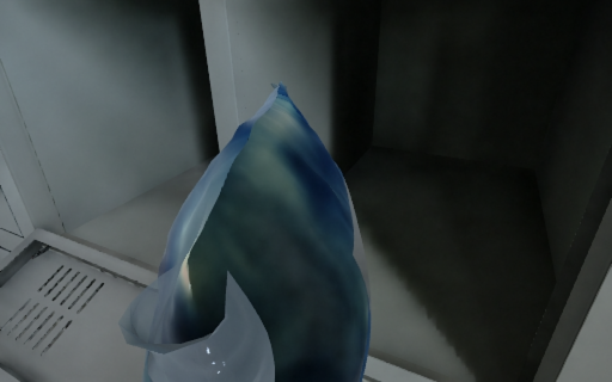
**I'd like the distance from the camera to the surface at (209, 269). Measure in cm. Tell me briefly.**
The surface at (209, 269) sits about 2.1 centimetres away.

**Please report the distance between the lens and the surface at (193, 135). Measure in cm. Tell me briefly.**
I'd say 51.4 centimetres.

**Which is nearer to the camera, would you say: the surface at (105, 306) or the surface at (595, 28)? Tell me briefly.**
The surface at (105, 306) is closest.

